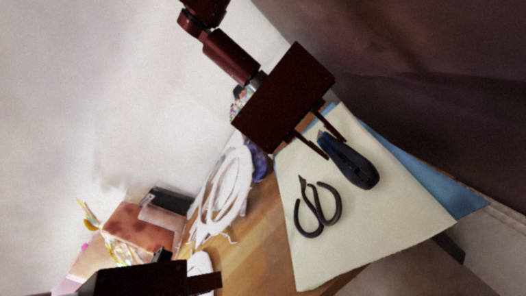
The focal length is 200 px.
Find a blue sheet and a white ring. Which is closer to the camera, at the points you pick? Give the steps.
Blue sheet: pixel (456, 206), depth ~ 20.8 cm
White ring: pixel (218, 226), depth ~ 52.3 cm
Comparison: 20.8 < 52.3
Closer to the camera: blue sheet
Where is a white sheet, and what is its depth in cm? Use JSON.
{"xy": [201, 236], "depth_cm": 60.7}
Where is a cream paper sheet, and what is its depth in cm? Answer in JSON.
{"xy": [399, 196], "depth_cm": 24.9}
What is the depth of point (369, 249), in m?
0.24
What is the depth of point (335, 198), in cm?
31.0
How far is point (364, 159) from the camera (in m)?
0.27
